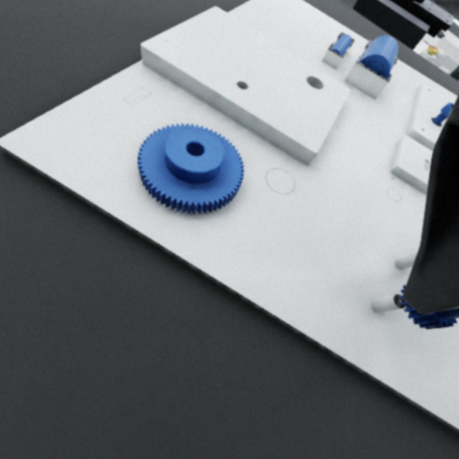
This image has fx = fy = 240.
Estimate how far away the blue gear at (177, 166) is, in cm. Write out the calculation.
Actual size ≈ 6.1 cm
Edge pixels: (137, 160), (243, 177)
Size in the image = √((243 - 137)² + (177 - 160)²) = 107 px
Depth = focal length · actual size / size in the image = 240 · 6.1 / 107 = 13.7 cm
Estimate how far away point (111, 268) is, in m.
0.126
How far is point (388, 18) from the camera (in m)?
0.452
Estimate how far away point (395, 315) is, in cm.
14.9
